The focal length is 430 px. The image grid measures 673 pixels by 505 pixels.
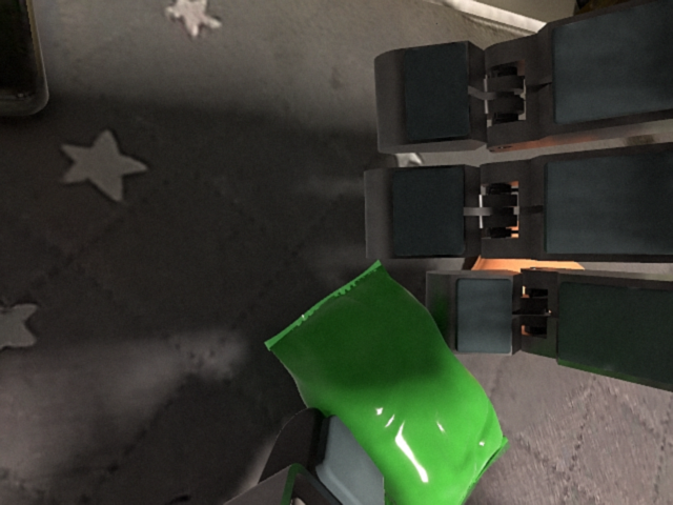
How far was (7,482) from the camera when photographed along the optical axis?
11.3 centimetres

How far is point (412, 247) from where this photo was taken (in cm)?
11.1

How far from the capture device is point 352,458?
0.325 ft

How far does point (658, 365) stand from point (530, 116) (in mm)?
68

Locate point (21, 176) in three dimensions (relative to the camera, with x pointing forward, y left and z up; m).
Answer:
(0.138, 0.102, 0.025)

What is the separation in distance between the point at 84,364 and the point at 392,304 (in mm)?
94

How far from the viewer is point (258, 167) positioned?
0.176m

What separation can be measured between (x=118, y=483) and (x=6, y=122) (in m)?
0.120

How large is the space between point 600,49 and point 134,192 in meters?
0.144

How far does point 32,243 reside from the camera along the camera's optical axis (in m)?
0.133

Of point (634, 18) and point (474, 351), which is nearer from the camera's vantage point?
point (634, 18)

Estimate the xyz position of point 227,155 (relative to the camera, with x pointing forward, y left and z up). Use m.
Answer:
(0.172, 0.044, 0.039)

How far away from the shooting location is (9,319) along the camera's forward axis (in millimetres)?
125

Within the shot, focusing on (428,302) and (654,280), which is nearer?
(654,280)

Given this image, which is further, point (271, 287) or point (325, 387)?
point (271, 287)

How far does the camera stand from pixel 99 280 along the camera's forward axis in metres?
0.138

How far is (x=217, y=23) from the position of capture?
0.191 metres
